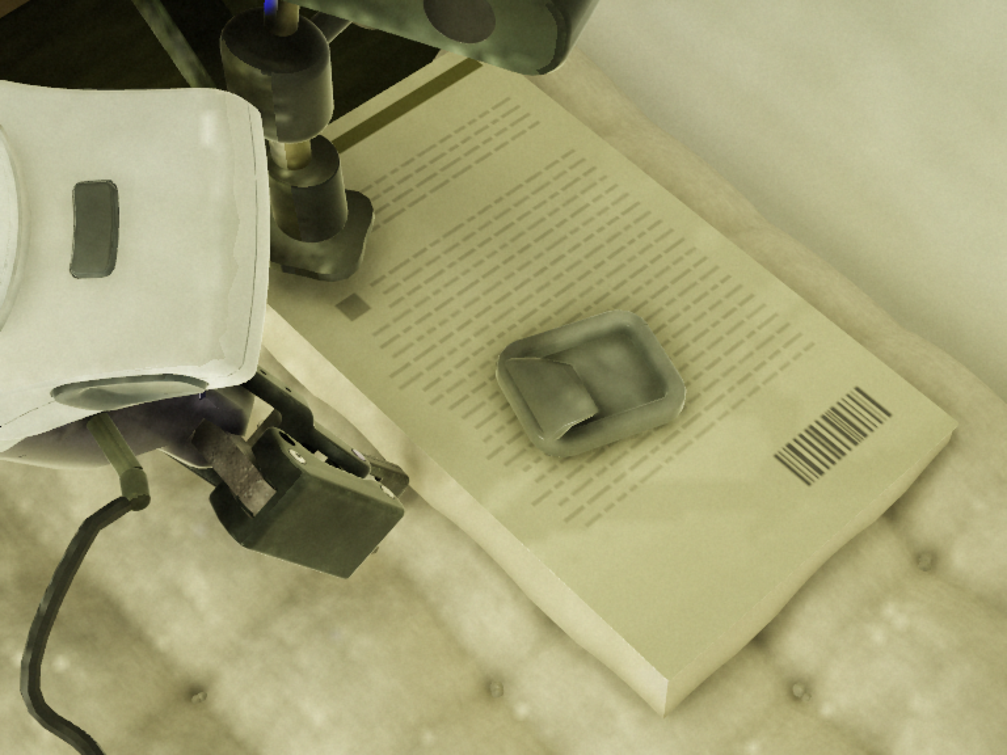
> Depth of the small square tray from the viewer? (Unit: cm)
~54.1 centimetres
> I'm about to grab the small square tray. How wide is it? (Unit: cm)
~5.3 centimetres
